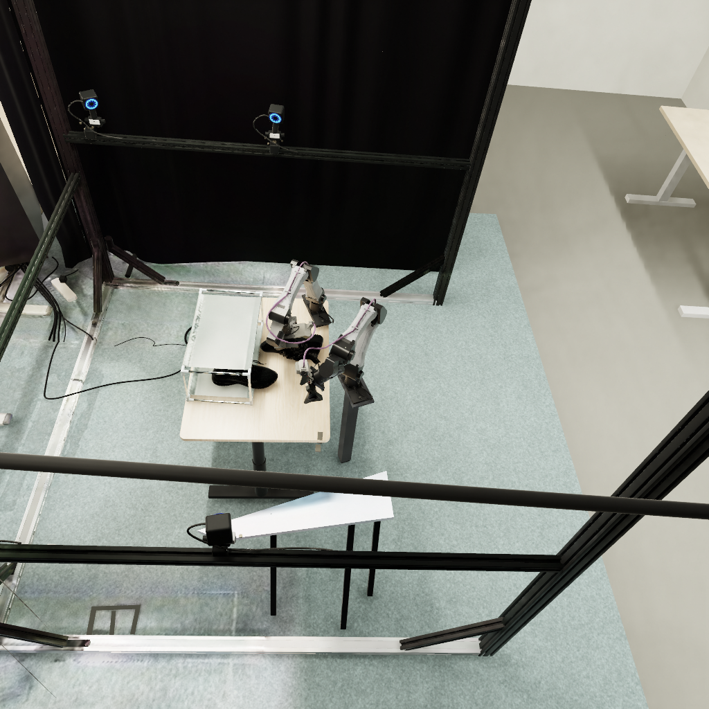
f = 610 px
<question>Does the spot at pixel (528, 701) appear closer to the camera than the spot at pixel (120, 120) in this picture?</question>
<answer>yes</answer>
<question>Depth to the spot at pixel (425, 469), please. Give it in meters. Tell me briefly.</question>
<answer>The spot at pixel (425, 469) sits 3.1 meters from the camera.</answer>
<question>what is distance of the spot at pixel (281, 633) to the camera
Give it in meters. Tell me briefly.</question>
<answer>The distance from the camera to the spot at pixel (281, 633) is 2.6 meters.</answer>
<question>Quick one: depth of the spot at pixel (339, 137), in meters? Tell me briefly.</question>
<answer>The spot at pixel (339, 137) is at a depth of 3.3 meters.</answer>
